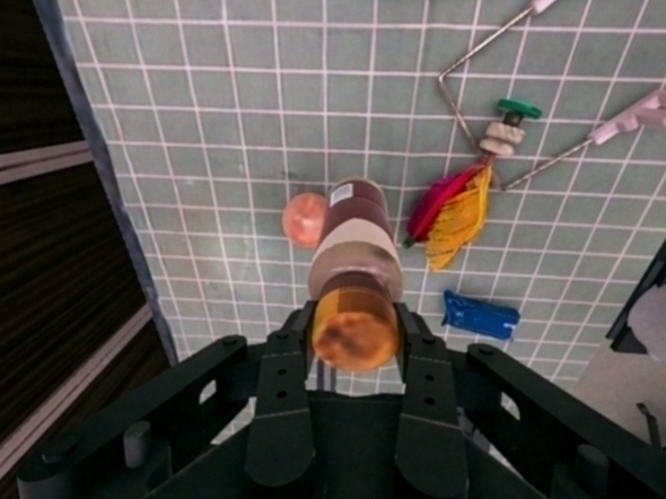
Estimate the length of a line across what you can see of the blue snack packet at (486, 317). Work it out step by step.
Real size ≈ 9.5 cm
Edges: (446, 307), (515, 325)
Size in pixels = √((515 − 446)² + (325 − 307)²) = 71 px
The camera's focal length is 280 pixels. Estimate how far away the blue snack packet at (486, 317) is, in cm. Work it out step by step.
Depth = focal length × real size ÷ size in pixels = 280 × 9.5 ÷ 71 = 37.5 cm
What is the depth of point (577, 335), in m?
0.416
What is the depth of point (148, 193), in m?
0.351
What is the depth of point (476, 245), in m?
0.357
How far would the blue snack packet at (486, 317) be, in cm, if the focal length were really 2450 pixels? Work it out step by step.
Depth = focal length × real size ÷ size in pixels = 2450 × 9.5 ÷ 71 = 327.8 cm
